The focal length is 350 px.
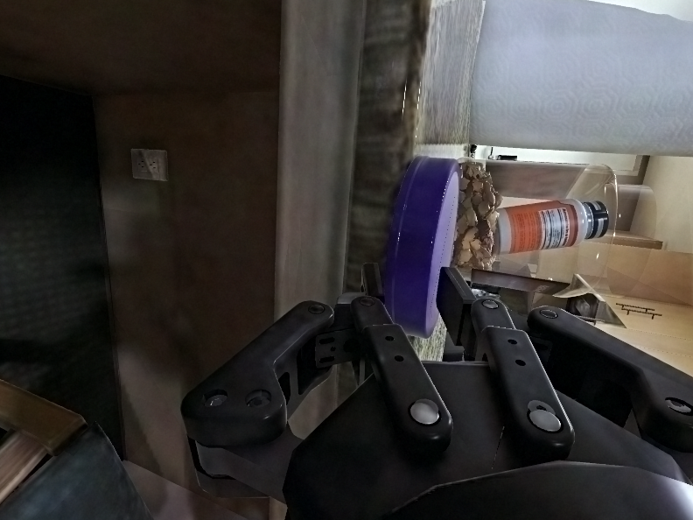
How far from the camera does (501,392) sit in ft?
0.270

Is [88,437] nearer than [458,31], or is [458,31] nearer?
[458,31]

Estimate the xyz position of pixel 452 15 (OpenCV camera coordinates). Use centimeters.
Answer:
(7.3, -16.7, 24.5)

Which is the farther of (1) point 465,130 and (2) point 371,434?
(1) point 465,130

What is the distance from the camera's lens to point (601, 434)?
0.076 meters

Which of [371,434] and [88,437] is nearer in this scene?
[371,434]

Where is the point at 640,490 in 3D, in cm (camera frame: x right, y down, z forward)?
(3.3, 2.6, 3.7)

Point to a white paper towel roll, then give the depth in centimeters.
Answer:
(545, 73), 40.3 centimeters

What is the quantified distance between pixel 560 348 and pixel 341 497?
10.1 cm

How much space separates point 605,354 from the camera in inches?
3.96

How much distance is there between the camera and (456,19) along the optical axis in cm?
26.0

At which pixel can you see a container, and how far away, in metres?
[540, 205], 0.304 metres

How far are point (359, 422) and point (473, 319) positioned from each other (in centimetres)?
6.2

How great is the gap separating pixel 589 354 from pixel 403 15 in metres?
0.175

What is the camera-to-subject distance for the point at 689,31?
1.207ft

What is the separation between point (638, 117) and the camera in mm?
394

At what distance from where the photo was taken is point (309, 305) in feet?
0.403

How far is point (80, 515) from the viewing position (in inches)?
15.79

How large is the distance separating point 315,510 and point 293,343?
0.048 metres
